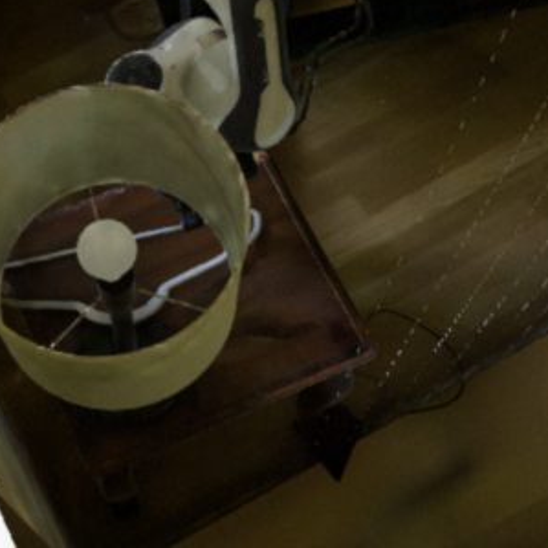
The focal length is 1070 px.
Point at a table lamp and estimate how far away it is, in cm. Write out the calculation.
Pixel: (101, 140)
Endpoints: (5, 343), (217, 131)
Apparent span = √((217 - 5)² + (343 - 131)²) = 300 px
Actual span ≈ 28.8 cm
Distance from the camera = focal length × actual span / apparent span = 1070 × 28.8 / 300 = 102.7 cm
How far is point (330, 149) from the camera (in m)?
2.123
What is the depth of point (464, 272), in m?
2.004
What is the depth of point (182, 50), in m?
1.197
